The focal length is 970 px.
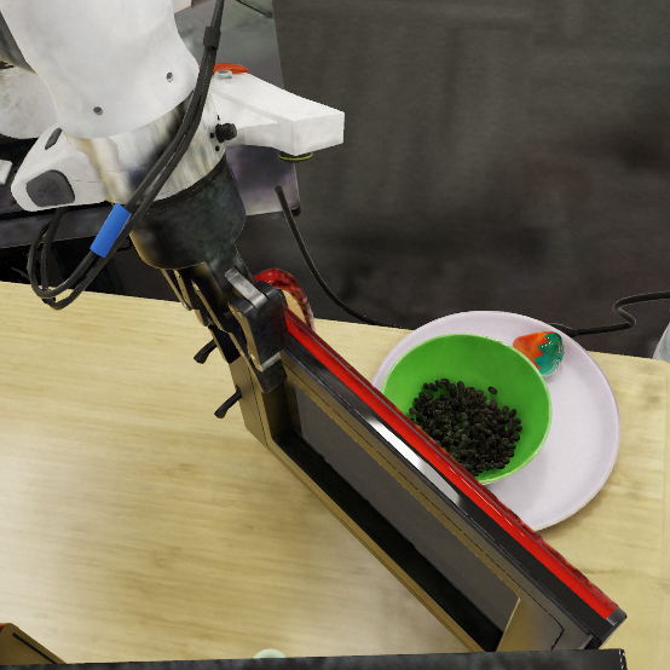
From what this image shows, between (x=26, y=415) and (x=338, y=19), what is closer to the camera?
(x=26, y=415)

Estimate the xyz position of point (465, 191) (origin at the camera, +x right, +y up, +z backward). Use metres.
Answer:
(0.291, 0.320, -2.201)

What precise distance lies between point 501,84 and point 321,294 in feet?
2.406

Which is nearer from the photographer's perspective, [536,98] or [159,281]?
[159,281]

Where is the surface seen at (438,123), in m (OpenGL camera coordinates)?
(0.242, 0.494, -2.313)

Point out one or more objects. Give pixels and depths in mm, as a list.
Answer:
- bright green bowl [502,361]: 950 mm

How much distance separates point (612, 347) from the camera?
1.968 m

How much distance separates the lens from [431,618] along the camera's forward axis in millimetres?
874

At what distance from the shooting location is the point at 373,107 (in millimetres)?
2353

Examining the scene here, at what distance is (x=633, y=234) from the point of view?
2.116 meters

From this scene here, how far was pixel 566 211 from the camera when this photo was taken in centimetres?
215.8

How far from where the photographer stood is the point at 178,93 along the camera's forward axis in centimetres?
54.2

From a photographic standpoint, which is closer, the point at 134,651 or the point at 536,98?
the point at 134,651

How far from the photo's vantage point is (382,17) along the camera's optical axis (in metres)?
2.516

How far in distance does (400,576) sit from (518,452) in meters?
0.175

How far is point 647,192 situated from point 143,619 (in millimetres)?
1655

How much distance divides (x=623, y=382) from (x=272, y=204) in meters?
0.464

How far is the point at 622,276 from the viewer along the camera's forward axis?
6.754ft
